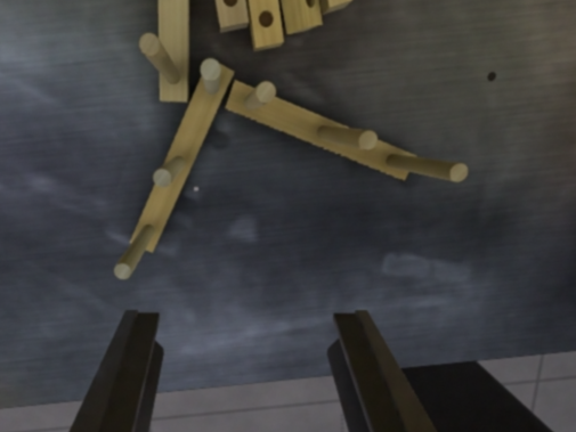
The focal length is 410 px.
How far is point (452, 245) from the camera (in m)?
0.324
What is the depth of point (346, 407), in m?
0.128
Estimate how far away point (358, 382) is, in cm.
11.6
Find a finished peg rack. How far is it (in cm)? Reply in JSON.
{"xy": [308, 131], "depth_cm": 27.8}
